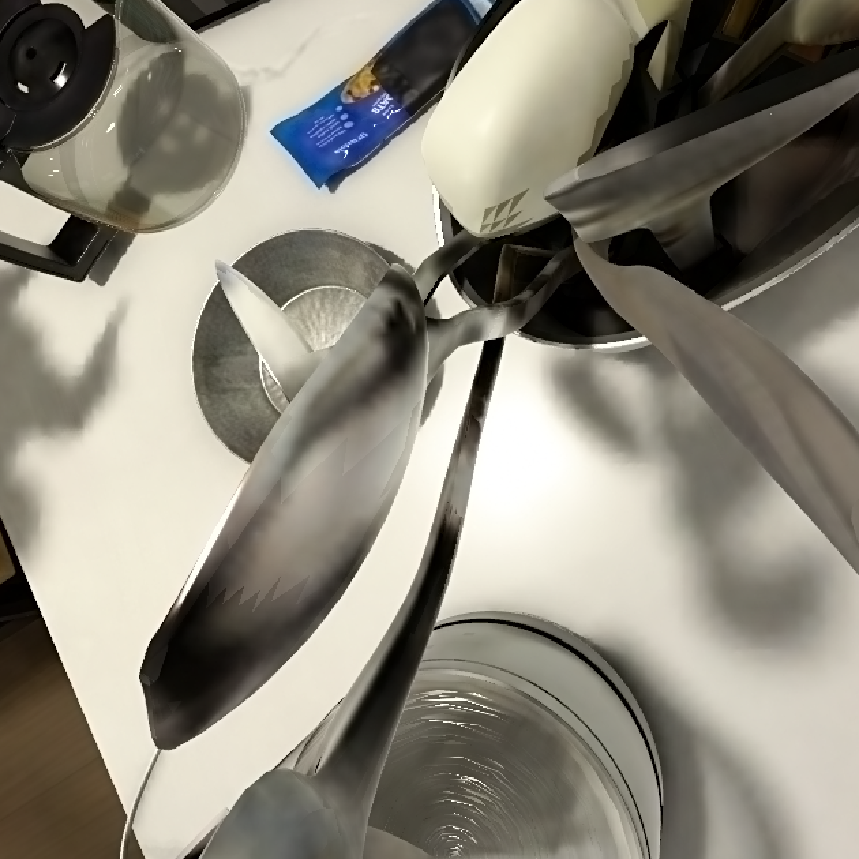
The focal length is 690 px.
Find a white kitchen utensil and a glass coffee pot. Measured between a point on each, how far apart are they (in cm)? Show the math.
White kitchen utensil: at (486, 128), depth ≈ 17.4 cm
Glass coffee pot: at (59, 94), depth ≈ 34.1 cm
Difference in the image plane ≈ 22.2 cm
Depth difference = 34.1 - 17.4 = 16.7 cm
Distance = √(difference in the image plane² + depth difference²) = √(22.2² + 16.7²) = 27.8 cm
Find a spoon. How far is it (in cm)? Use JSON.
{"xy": [304, 854], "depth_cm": 5.4}
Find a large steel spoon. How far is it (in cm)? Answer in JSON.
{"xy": [366, 420], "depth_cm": 8.0}
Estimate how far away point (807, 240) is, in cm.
22.3
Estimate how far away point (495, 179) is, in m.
0.181
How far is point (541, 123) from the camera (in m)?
0.179
